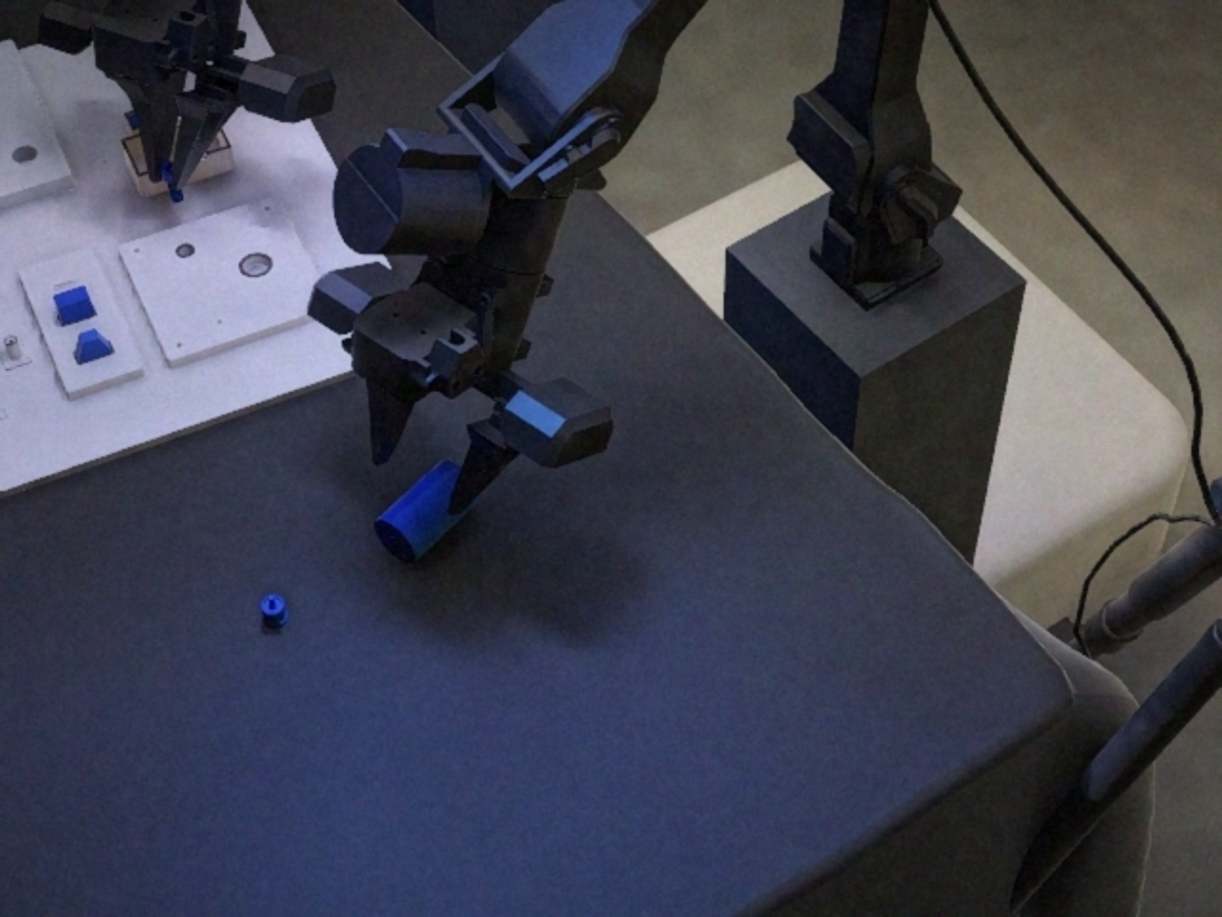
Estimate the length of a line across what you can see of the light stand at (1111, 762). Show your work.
Actual size: about 2.5 cm
Endpoints: (1099, 752), (1134, 782)
Apparent size = sqrt((1134 - 1099)^2 + (782 - 752)^2) = 46 px
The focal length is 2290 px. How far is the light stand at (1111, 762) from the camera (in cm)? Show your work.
Distance = focal length * actual size / apparent size = 2290 * 2.5 / 46 = 124.5 cm
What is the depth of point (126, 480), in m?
1.40
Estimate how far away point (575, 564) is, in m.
1.35
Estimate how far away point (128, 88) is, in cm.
144.6
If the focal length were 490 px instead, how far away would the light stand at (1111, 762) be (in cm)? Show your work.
Distance = focal length * actual size / apparent size = 490 * 2.5 / 46 = 26.6 cm
